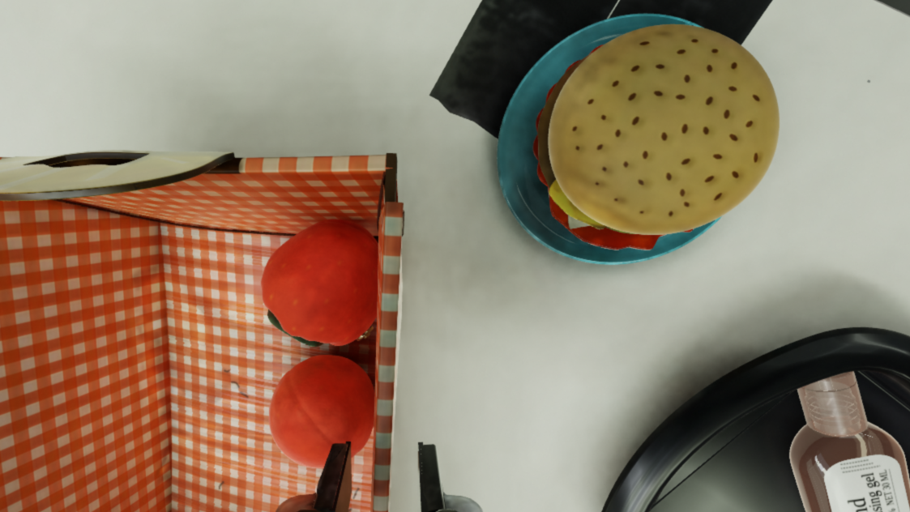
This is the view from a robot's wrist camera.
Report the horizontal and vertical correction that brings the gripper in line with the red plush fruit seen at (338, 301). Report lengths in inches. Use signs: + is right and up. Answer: (-0.7, +2.5)
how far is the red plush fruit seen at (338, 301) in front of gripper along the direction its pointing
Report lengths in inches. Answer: 0.3
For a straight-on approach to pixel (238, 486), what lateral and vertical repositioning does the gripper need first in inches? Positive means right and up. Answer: (-3.5, -2.6)
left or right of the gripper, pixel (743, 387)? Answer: right
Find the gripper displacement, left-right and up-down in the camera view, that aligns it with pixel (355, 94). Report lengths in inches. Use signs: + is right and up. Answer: (-0.6, +5.8)
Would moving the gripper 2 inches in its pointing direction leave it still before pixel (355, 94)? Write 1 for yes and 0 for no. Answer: 1
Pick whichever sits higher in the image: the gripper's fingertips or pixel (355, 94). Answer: pixel (355, 94)
